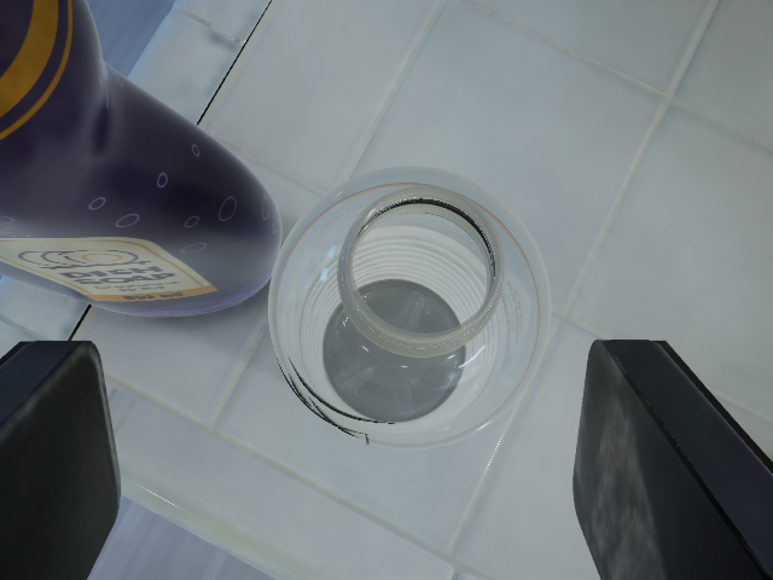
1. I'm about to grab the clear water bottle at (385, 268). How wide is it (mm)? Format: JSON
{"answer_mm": 56}
